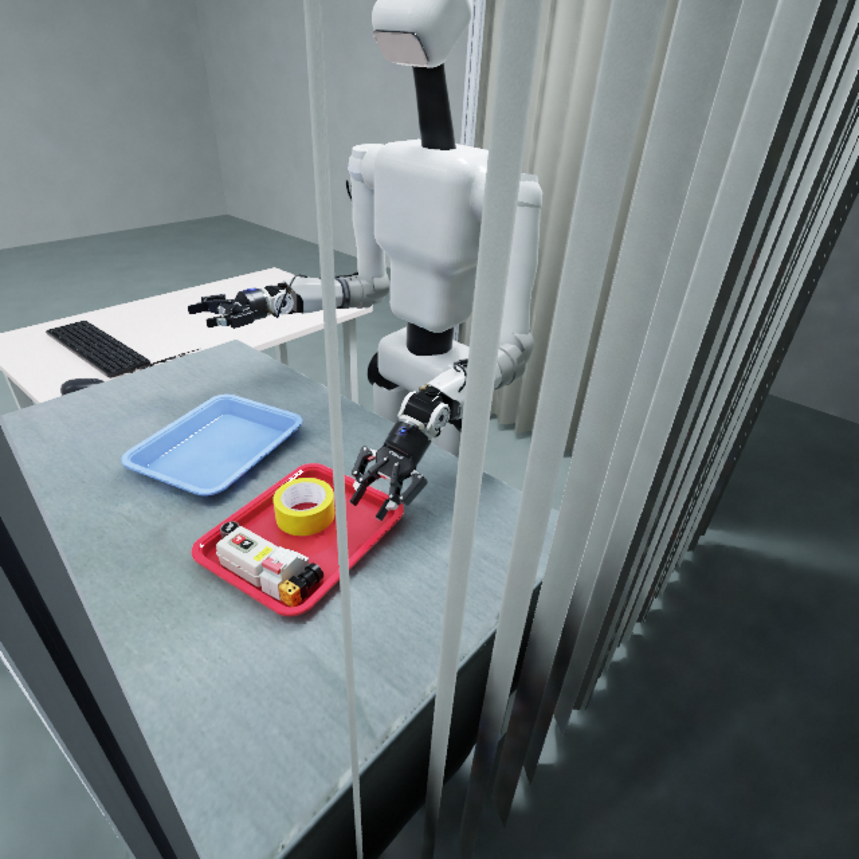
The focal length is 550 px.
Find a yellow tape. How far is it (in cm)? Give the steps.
Location: (312, 524)
Opposite edges: (273, 506), (334, 506)
Apparent span = 334 - 273 = 61 px
Physical span ~ 10.8 cm
Distance = focal length * physical span / apparent span = 550 * 10.8 / 61 = 97.4 cm
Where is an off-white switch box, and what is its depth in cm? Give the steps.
Location: (246, 564)
Opposite edges: (234, 572), (256, 534)
Apparent span = sqrt((256 - 234)**2 + (572 - 534)**2) = 44 px
Physical span ~ 7.1 cm
Distance = focal length * physical span / apparent span = 550 * 7.1 / 44 = 88.8 cm
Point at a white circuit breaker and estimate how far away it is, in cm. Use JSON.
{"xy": [283, 559], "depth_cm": 88.4}
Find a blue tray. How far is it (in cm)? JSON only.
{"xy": [184, 463], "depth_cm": 116.7}
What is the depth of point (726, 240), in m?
0.749
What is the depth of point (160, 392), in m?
1.412
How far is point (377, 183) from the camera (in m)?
1.203
